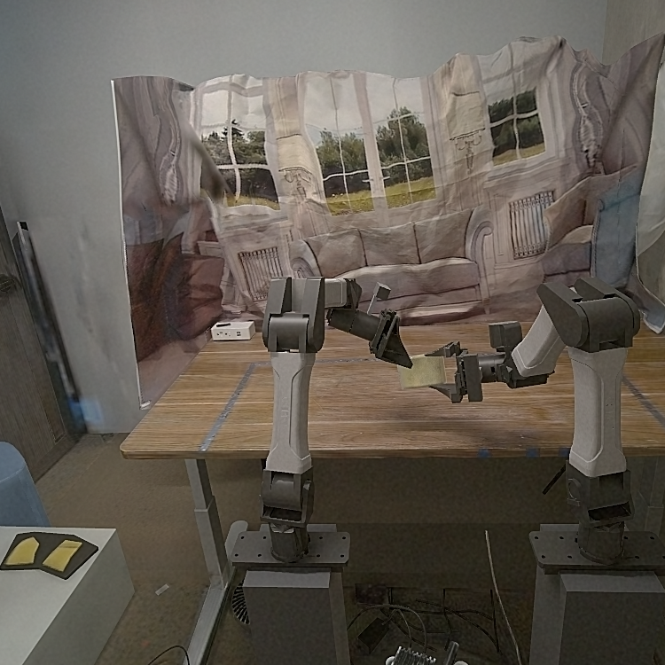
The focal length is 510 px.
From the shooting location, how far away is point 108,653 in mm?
1691

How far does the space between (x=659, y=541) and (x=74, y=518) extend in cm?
232.0

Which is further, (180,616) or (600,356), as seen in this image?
(180,616)

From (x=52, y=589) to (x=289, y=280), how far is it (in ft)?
4.49

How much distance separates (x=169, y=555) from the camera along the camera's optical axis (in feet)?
6.79

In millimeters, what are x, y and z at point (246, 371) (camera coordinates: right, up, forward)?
(-266, -119, 1581)

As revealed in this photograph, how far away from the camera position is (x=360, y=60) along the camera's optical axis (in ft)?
7.30

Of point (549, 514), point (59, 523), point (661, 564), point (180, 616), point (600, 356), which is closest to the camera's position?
point (600, 356)

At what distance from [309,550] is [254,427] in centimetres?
44.9

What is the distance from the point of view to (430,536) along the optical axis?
204.5 centimetres

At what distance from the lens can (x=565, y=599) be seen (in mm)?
780

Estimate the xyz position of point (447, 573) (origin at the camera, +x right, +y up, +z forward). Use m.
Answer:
(0.418, -0.877, 1.875)

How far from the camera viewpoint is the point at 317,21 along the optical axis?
218.8 cm

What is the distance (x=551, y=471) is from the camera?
235.1cm

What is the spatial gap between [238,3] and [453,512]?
234.5 cm

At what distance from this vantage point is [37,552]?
5.611 ft

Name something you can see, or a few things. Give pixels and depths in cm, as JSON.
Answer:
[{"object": "yellow sponge", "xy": [432, 367], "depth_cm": 114.5}, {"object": "white power strip box", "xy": [220, 333], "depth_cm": 181.8}]

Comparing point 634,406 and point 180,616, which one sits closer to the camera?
point 634,406
